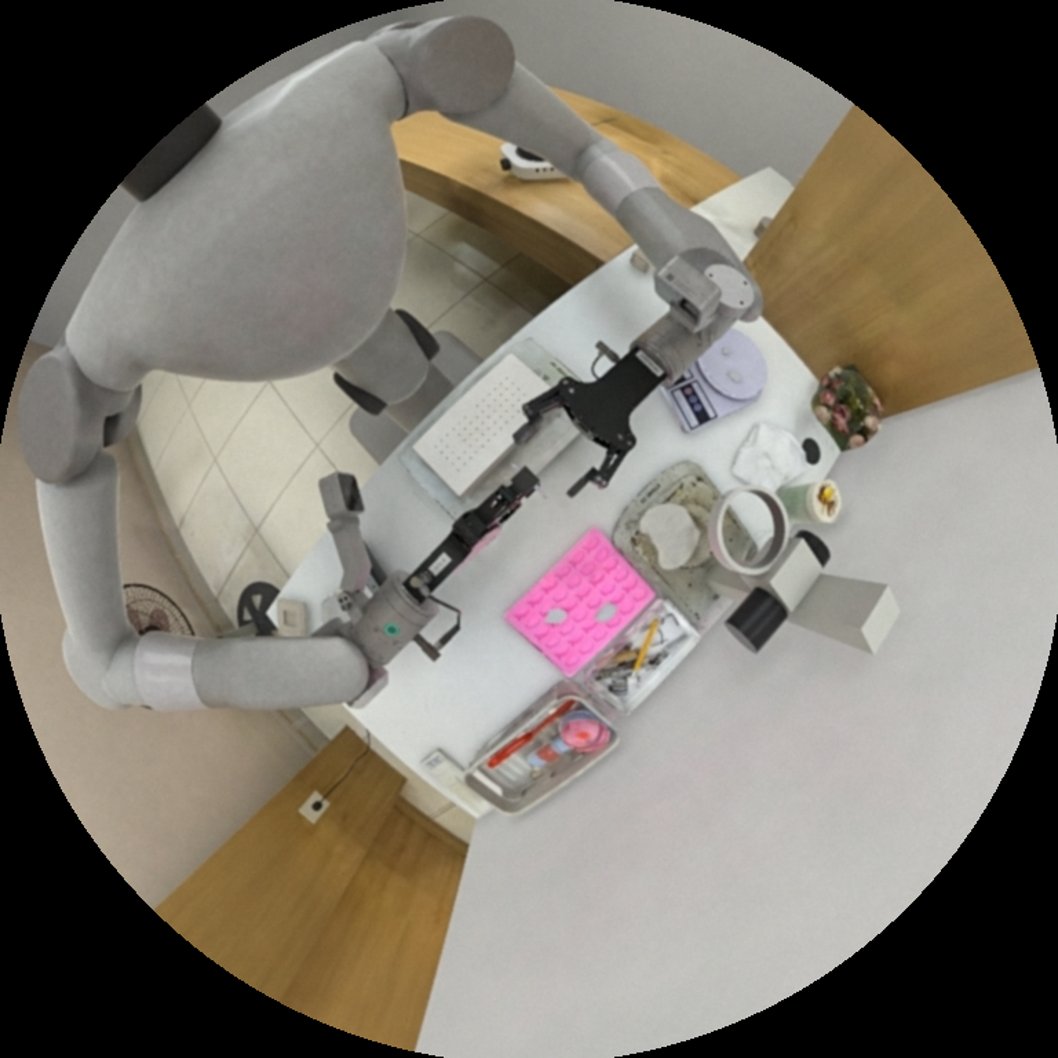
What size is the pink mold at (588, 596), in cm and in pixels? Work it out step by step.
Real span ≈ 19.7 cm
Edge pixels: (536, 648), (625, 560)
Apparent span = √((625 - 536)² + (648 - 560)²) = 125 px
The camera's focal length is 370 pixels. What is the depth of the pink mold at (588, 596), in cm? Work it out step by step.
Depth = focal length × real span / apparent span = 370 × 19.7 / 125 = 58.3 cm
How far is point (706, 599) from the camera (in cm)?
54.4
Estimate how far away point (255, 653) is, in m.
0.259
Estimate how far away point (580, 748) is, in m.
0.547
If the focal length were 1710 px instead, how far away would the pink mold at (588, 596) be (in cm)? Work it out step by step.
Depth = focal length × real span / apparent span = 1710 × 19.7 / 125 = 269.5 cm
